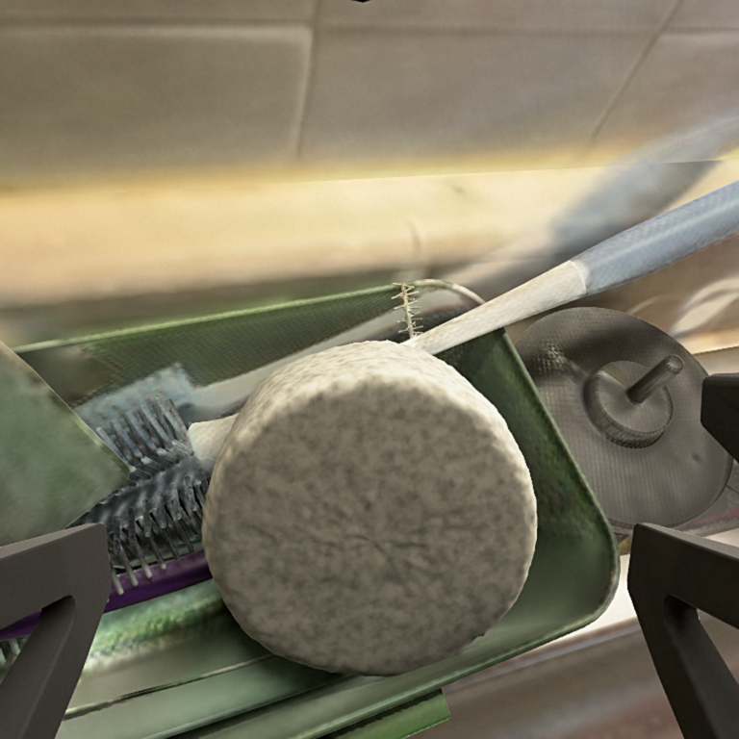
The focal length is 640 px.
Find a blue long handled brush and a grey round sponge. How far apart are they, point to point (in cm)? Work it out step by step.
Blue long handled brush: pixel (652, 246), depth ≈ 18.5 cm
Grey round sponge: pixel (320, 474), depth ≈ 15.6 cm
Gap in the image plane ≈ 11.1 cm
Depth gap = 18.5 - 15.6 = 2.9 cm
Straight-line distance = sqrt(gap in the image plane^2 + depth gap^2) = sqrt(11.1^2 + 2.9^2) = 11.5 cm
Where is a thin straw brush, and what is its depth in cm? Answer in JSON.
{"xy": [404, 291], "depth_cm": 19.3}
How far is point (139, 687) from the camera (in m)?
0.182
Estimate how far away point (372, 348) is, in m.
0.173
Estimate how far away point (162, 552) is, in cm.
21.2
